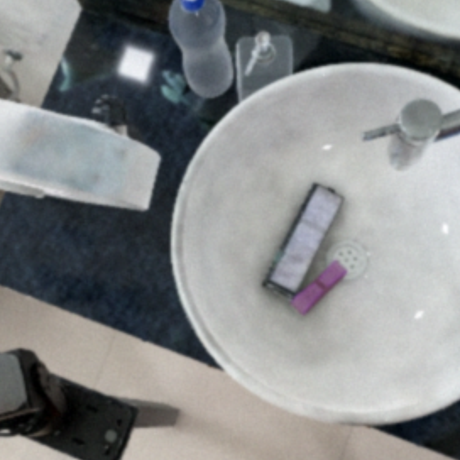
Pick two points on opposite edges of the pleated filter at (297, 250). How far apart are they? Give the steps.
Physical span: about 15.2 cm
Opposite edges: (276, 293), (329, 188)
Span in pixels = sqrt((329 - 276)^2 + (293 - 188)^2) = 118 px
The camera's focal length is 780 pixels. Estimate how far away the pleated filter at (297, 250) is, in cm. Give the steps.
Distance from the camera = focal length * physical span / span in pixels = 780 * 15.2 / 118 = 100.5 cm
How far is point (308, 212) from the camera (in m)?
0.99
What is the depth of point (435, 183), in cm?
97.4
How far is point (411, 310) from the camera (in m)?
0.97
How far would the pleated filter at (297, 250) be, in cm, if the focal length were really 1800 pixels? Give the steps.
Distance from the camera = focal length * physical span / span in pixels = 1800 * 15.2 / 118 = 231.9 cm
